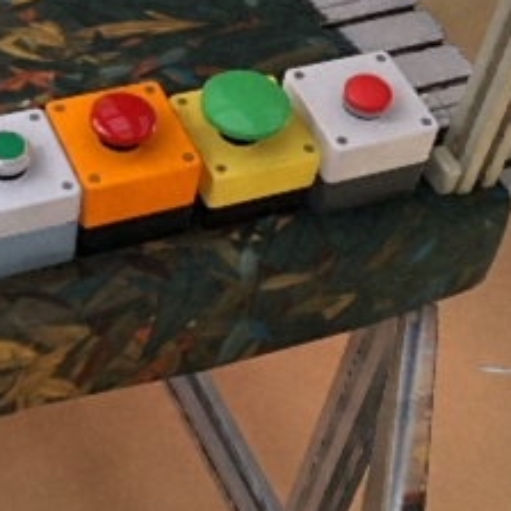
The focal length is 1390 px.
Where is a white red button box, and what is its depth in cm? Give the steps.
Location: (363, 112)
Edges: (349, 57), (381, 200)
Size in the image = √((381 − 349)² + (200 − 57)²) = 147 px
True size ≈ 9.4 cm
Depth = focal length × true size ÷ size in the image = 1390 × 9.4 ÷ 147 = 88.9 cm
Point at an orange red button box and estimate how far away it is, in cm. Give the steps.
Location: (115, 167)
Edges: (112, 89), (145, 243)
Size in the image = √((145 − 112)² + (243 − 89)²) = 157 px
True size ≈ 9.9 cm
Depth = focal length × true size ÷ size in the image = 1390 × 9.9 ÷ 157 = 87.6 cm
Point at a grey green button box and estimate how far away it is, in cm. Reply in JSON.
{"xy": [17, 160], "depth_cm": 78.9}
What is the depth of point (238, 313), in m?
0.865
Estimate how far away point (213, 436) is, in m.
1.458
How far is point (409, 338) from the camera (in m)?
0.943
